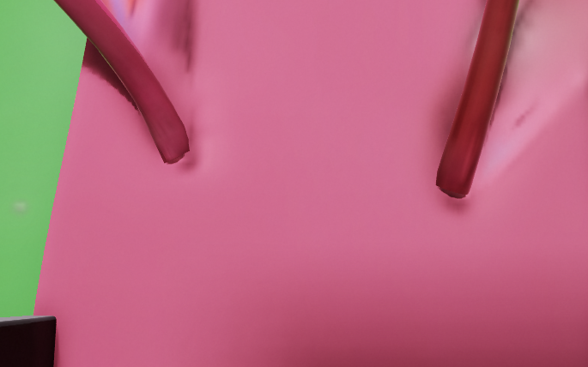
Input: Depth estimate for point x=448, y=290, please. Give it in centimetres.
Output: 7.4
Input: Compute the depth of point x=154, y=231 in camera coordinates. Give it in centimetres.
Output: 7.5
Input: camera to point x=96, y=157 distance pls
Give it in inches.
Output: 3.0
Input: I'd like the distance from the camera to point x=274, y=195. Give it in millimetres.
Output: 75
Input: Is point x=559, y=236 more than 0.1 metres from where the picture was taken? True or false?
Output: False
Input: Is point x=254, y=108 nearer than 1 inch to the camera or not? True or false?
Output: False
